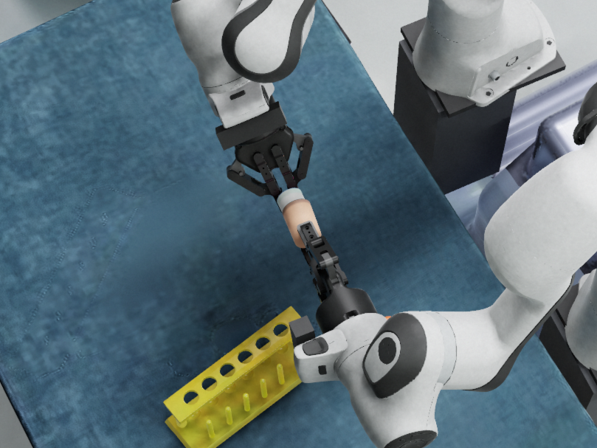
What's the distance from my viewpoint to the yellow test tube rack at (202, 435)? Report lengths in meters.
2.44
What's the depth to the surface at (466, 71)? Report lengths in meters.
2.60
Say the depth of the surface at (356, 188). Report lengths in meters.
2.61
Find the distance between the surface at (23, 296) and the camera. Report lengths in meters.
2.54
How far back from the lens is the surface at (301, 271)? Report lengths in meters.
2.55
